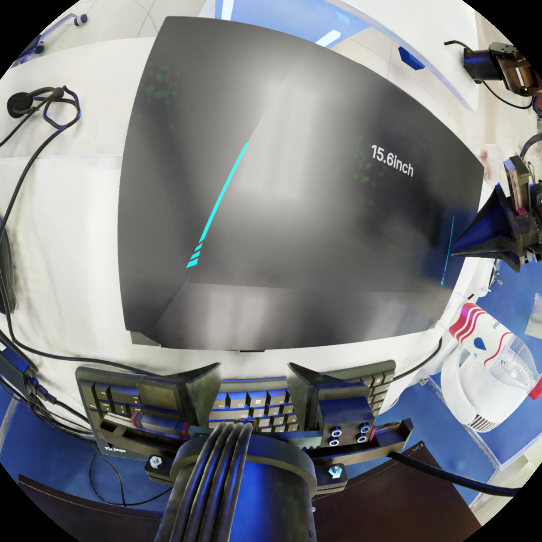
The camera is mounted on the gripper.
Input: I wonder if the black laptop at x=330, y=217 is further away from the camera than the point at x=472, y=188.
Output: No.
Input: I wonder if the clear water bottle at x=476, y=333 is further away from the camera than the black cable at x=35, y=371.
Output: Yes.
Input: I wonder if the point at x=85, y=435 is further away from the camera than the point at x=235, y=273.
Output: Yes.
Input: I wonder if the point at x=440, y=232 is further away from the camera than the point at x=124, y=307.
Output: Yes.
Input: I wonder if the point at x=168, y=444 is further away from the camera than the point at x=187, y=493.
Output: Yes.
